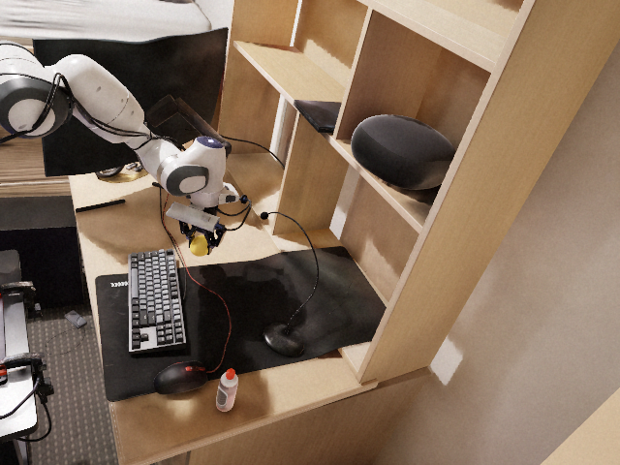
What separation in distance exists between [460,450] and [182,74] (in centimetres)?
144.3

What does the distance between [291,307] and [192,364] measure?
352 mm

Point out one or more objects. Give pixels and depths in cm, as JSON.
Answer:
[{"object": "black microphone stand", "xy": [288, 339], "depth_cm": 122.1}, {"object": "keyboard", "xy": [160, 294], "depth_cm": 122.6}, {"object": "bottle", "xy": [229, 392], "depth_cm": 99.2}, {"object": "computer mouse", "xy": [166, 385], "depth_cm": 102.8}]

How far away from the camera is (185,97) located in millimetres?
1562

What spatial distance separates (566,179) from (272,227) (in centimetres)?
89.2

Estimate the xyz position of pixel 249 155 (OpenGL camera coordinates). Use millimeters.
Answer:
(-262, 333, -1982)

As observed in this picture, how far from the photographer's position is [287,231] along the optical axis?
62.34 inches

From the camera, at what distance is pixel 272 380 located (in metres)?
1.13

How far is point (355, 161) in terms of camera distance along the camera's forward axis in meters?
1.10

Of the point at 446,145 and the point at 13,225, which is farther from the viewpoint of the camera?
the point at 13,225

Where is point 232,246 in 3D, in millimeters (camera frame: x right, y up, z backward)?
(-256, -46, -1507)

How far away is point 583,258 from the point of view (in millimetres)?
963

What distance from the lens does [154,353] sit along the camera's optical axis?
1117mm

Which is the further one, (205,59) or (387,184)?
(205,59)

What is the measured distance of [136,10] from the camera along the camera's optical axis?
2.15 metres

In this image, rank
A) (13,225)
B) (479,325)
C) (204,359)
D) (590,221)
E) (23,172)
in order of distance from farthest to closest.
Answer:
1. (23,172)
2. (13,225)
3. (479,325)
4. (204,359)
5. (590,221)

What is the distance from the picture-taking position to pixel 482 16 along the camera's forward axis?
104.0 cm

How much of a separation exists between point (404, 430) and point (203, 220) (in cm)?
99.6
